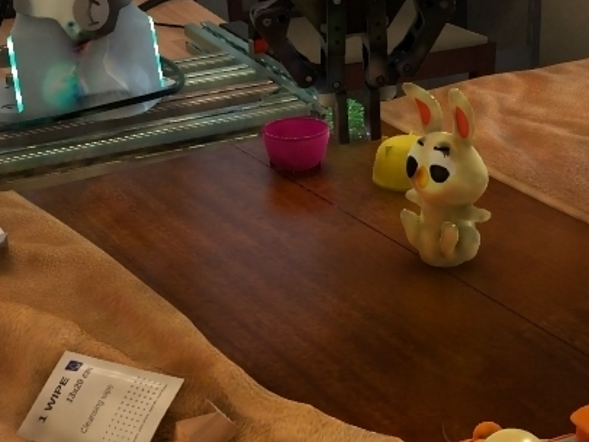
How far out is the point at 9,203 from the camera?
102.6 cm

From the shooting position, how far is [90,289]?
865 millimetres

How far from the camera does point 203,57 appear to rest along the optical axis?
1.489 m

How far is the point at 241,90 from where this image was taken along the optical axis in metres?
1.349

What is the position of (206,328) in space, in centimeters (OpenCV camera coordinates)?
(-5.9, 7.2, 82.7)

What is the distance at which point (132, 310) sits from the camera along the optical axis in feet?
2.674

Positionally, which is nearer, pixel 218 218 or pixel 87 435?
pixel 87 435

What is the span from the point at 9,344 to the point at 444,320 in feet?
0.921

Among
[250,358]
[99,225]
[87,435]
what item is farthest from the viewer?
[99,225]

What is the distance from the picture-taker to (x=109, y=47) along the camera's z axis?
1218 mm

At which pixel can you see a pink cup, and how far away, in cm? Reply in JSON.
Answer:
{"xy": [289, 154], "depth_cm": 107.0}

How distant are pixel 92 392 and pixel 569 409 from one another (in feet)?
0.898

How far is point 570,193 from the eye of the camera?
0.990 meters

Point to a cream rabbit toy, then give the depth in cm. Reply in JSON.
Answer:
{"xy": [456, 186], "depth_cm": 85.6}

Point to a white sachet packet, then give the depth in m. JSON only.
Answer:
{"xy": [109, 397], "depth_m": 0.699}

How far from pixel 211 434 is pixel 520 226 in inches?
14.97

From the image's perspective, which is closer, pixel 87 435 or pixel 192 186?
pixel 87 435

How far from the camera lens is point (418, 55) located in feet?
2.667

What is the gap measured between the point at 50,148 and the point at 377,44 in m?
0.504

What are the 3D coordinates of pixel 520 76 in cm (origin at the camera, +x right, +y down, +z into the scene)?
(23.4, -15.1, 128.8)
